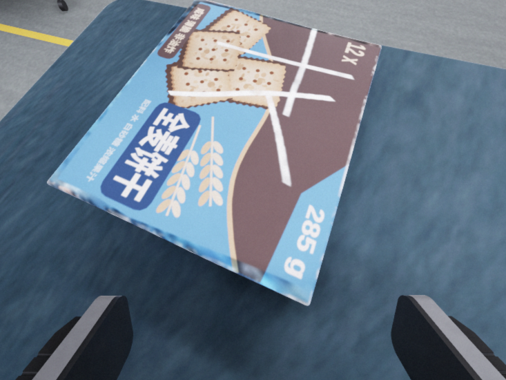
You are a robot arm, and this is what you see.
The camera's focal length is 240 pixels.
Alignment to the blue snack box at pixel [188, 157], two components please: lateral and vertical. Answer: The offset is 37 mm left and 38 mm up.
What is the two-direction offset between the gripper axis and pixel [141, 41]? Answer: 114 mm left and 124 mm up, then it's aligned.
From the tips of the fingers, how far forward along the approach axis is the blue snack box? Answer: Still 57 mm.
How far away does pixel [141, 41] sit from the point where this was shot? Answer: Its depth is about 239 mm.
What side-to-side motion aligns the claw with pixel [219, 277]? Answer: 23 mm left, more or less.
